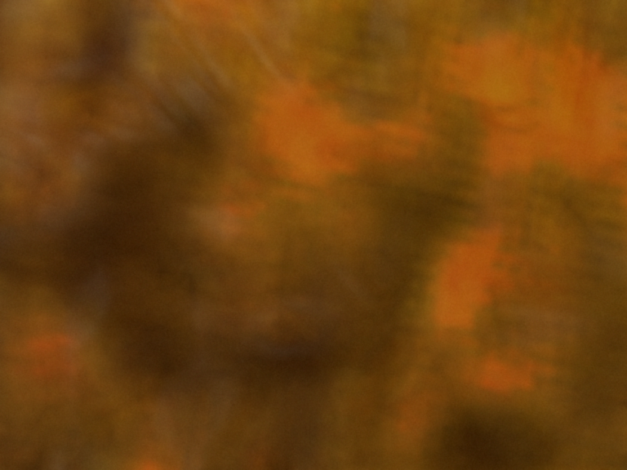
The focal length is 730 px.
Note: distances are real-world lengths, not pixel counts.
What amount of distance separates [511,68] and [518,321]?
26mm

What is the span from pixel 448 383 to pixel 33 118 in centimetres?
5.0

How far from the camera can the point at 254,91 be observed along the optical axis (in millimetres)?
72

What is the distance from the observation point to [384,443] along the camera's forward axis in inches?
3.06

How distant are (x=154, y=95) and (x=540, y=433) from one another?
53 mm

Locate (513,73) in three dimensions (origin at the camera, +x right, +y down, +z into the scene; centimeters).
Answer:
(2.0, -1.6, 7.5)

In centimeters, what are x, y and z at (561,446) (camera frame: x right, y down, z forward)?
(2.6, 2.2, 7.8)

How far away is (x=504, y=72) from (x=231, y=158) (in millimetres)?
29

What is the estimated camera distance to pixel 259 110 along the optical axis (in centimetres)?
7.2

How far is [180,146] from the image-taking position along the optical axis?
0.237ft

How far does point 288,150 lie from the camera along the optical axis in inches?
2.86

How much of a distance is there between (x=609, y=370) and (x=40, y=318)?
0.194 feet

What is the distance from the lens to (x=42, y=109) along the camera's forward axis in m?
0.072

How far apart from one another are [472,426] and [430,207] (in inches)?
0.94

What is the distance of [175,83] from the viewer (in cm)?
7.2

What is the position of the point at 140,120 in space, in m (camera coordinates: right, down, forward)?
(-0.017, -0.011, 0.072)

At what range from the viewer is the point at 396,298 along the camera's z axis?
0.247 feet

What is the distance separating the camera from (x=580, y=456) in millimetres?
78
